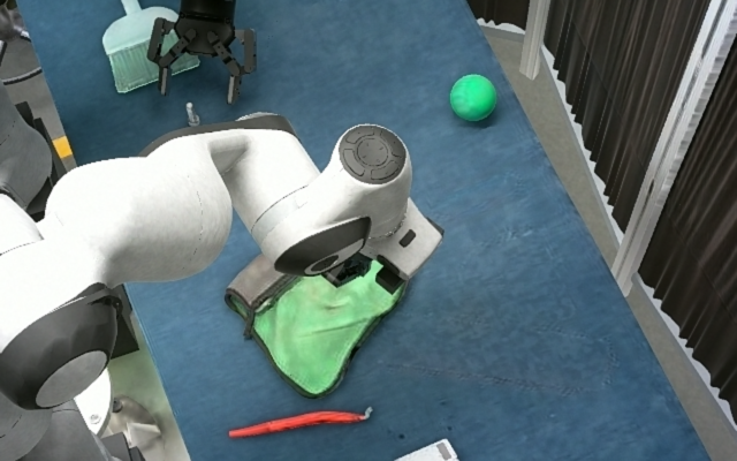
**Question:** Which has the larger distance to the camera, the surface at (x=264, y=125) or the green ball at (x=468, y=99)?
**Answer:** The green ball at (x=468, y=99)

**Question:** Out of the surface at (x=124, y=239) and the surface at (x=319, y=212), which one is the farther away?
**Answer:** The surface at (x=319, y=212)

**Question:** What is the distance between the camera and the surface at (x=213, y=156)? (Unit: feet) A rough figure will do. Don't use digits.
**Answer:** Five feet

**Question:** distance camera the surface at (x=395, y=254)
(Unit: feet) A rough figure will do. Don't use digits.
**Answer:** Five feet

